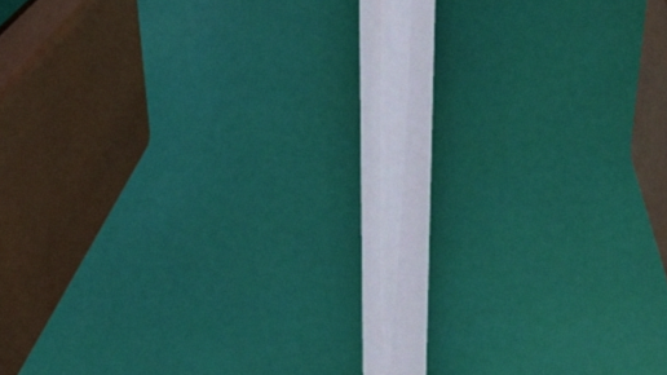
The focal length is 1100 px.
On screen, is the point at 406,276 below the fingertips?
yes
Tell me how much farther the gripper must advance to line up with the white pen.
approx. 0.034 metres
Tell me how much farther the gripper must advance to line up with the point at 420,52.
approx. 0.035 metres
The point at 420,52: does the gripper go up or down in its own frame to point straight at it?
down
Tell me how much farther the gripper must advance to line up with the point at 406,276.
approx. 0.034 metres
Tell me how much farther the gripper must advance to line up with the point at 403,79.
approx. 0.034 metres
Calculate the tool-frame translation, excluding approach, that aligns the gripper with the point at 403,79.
0.001 metres left and 0.017 metres down
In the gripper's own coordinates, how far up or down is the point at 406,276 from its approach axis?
0.042 metres down
